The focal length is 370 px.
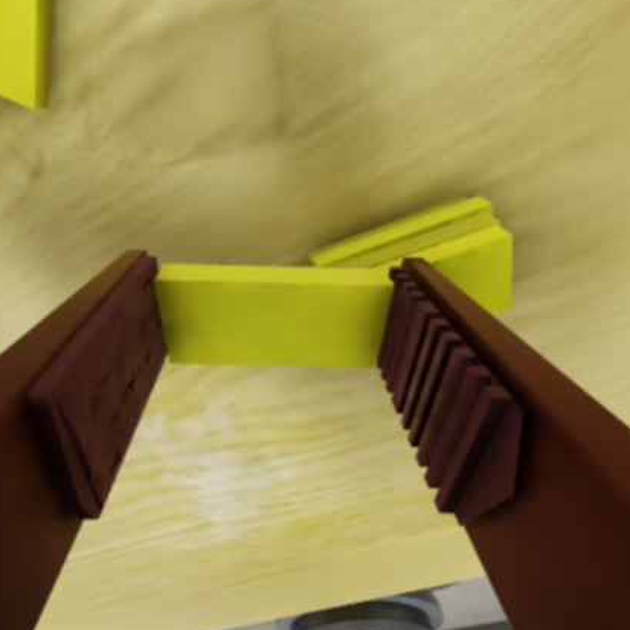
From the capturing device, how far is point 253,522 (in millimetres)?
192

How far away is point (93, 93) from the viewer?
0.303ft

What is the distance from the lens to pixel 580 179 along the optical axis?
0.395ft

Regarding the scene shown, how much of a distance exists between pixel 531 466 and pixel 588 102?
0.11 metres

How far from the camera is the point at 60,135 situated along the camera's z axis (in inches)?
3.73

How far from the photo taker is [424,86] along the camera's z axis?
10.3cm

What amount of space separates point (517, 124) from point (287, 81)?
0.194 ft

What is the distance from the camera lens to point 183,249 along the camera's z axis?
0.371 ft

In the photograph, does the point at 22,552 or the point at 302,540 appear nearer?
the point at 22,552

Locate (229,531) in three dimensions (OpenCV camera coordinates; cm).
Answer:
(-5.4, 13.2, 19.4)

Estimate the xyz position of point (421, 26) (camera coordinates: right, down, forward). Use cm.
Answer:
(2.0, -6.0, 9.8)

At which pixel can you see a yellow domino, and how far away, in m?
[293,331], 0.076 m

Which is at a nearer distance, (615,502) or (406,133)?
(615,502)

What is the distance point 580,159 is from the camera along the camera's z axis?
0.12m

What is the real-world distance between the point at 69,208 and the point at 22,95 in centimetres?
2.7

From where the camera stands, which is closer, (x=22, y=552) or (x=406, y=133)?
(x=22, y=552)

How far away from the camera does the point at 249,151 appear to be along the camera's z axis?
0.10m

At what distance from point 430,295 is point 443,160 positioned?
0.06 m
